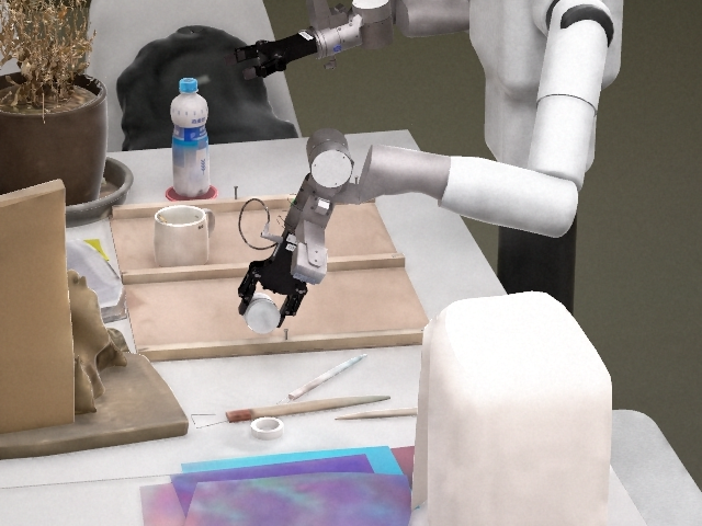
the depth at the white mug at (x=187, y=249)?
(a) 12.6 ft (b) 22.1 ft (c) 4.1 ft (d) 7.2 ft
(a)
the depth at point (x=328, y=278)?
(a) 23.1 ft (b) 12.6 ft
(b)
the depth at the plant pot at (x=53, y=126)?
(a) 25.5 ft (b) 13.0 ft
(b)
the depth at the plastic drink bottle at (x=192, y=159)?
(a) 13.5 ft (b) 31.4 ft (c) 20.6 ft
(a)
